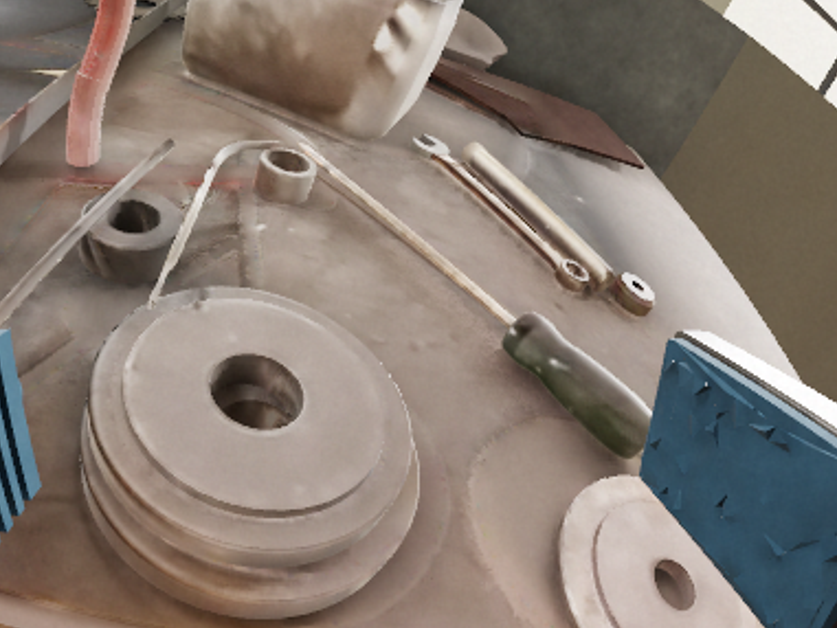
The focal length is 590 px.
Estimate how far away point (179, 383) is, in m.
0.16
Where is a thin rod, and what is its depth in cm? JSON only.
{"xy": [34, 279], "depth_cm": 17.3}
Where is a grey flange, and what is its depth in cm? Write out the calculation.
Pixel: (269, 345)
Edge pixels: (96, 353), (393, 501)
Size in pixels = √((393 - 96)² + (501 - 353)²) = 332 px
Actual size ≈ 9.5 cm
Distance = focal length × actual size / size in pixels = 590 × 9.5 / 332 = 16.9 cm
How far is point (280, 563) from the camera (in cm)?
14.4
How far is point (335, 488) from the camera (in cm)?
15.4
